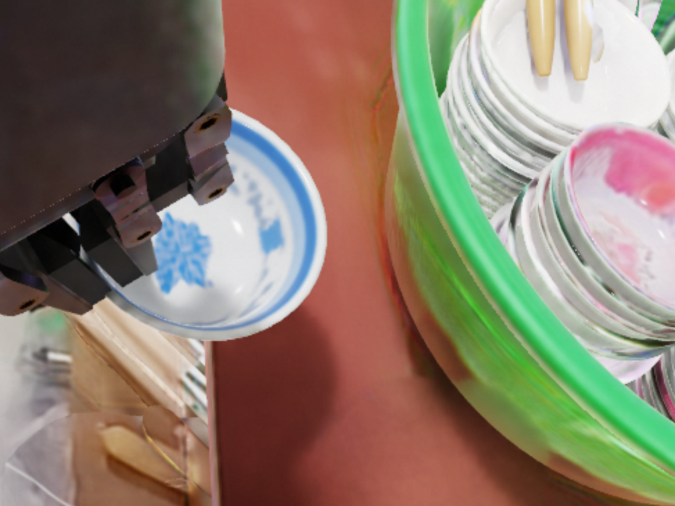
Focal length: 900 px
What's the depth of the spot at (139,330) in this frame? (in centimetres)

78.9

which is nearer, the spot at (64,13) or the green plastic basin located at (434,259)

spot at (64,13)

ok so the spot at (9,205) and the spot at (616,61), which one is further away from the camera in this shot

spot at (616,61)

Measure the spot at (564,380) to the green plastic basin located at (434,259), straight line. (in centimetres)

9.0

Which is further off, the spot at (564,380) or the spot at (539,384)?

spot at (539,384)

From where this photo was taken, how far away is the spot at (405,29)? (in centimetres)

33.0

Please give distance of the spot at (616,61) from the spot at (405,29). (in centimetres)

13.6

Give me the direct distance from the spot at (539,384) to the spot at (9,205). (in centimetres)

23.5

